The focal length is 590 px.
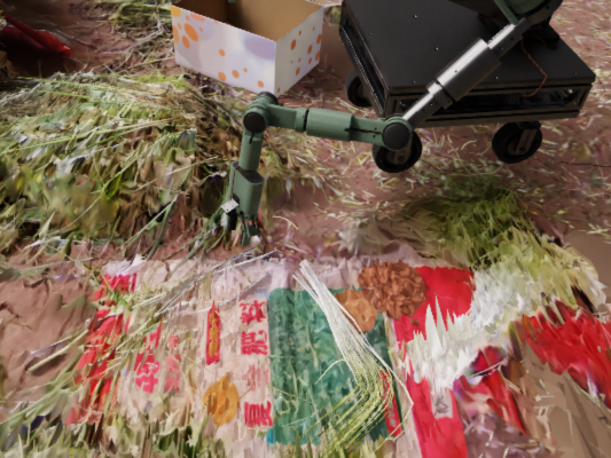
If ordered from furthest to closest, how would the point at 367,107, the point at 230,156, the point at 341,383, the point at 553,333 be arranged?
the point at 367,107 > the point at 230,156 > the point at 553,333 > the point at 341,383

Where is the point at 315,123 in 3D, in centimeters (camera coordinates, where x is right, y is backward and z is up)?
(2.2, -127.1, 22.8)

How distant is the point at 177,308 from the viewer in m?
1.42

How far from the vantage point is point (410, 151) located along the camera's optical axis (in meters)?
1.75

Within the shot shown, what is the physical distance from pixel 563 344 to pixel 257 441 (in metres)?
0.75

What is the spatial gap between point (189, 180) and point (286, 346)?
0.52m

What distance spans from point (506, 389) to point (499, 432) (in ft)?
0.37

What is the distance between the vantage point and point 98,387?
126.2 centimetres

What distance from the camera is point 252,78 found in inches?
79.80

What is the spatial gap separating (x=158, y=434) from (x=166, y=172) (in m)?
0.68

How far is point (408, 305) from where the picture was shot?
4.833 feet

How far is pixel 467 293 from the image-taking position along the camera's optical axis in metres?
1.52

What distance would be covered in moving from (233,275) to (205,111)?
21.26 inches

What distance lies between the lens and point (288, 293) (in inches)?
58.15

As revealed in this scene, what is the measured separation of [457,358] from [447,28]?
3.149ft

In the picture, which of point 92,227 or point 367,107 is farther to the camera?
point 367,107

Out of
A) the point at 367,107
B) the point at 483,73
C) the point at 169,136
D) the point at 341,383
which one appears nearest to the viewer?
the point at 483,73

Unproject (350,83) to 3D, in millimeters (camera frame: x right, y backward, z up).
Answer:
(147, -1949, 481)

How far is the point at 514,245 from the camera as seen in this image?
158.3cm

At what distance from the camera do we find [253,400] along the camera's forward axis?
50.29 inches

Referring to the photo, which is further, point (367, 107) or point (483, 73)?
point (367, 107)

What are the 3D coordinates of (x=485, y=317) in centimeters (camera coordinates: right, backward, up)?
(42.4, -139.4, -20.9)
